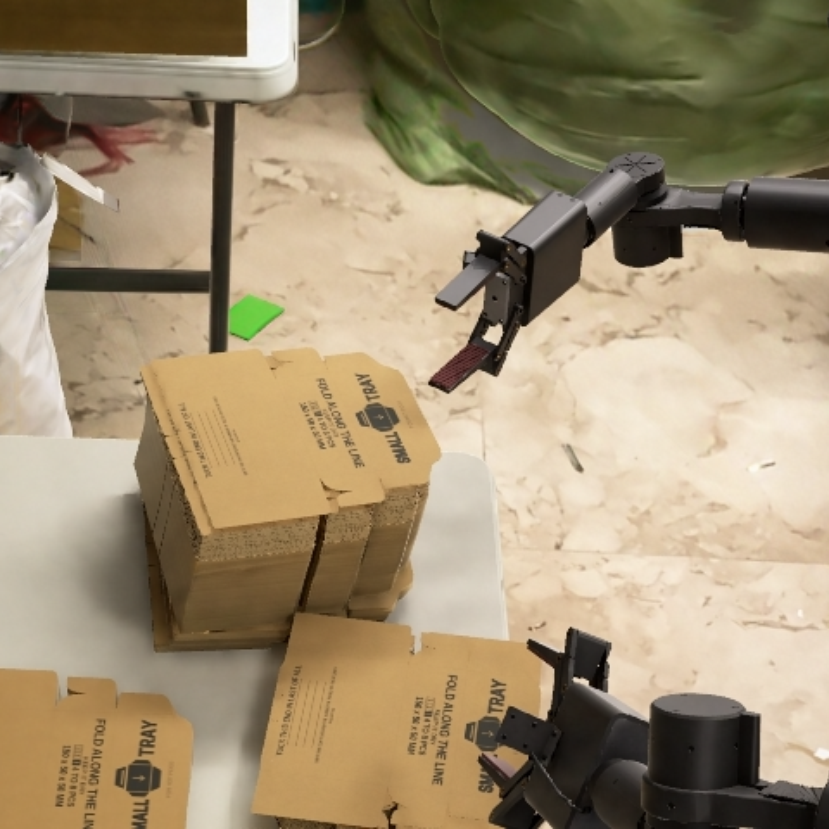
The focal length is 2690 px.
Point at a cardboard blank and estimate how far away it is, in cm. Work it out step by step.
Pixel: (239, 418)
Opposite edges: (181, 444), (423, 413)
Span in the image = √((423 - 181)² + (444 - 413)²) = 244 px
True span ≈ 22.1 cm
Distance = focal length · true span / span in the image = 2690 · 22.1 / 244 = 243.6 cm
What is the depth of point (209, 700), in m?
2.313
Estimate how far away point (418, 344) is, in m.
4.117
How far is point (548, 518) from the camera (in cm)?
378.4
